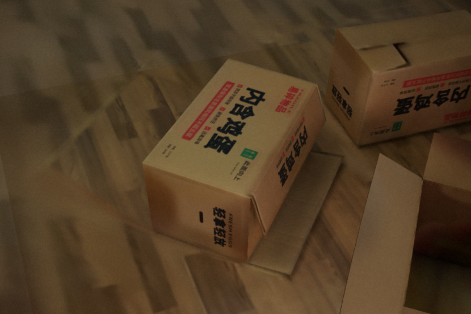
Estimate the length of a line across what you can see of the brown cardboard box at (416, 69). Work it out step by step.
True size ≈ 45.0 cm
Edges: (409, 18), (425, 130)
Size in pixels = √((425 − 409)² + (130 − 18)²) = 113 px
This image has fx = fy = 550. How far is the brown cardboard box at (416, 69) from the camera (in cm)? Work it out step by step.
Depth = focal length × true size ÷ size in pixels = 550 × 45.0 ÷ 113 = 219.0 cm
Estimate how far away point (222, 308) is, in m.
1.637
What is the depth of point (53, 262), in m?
1.691
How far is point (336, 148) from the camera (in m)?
2.163
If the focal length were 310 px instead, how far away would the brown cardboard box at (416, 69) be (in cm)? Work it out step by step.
Depth = focal length × true size ÷ size in pixels = 310 × 45.0 ÷ 113 = 123.5 cm
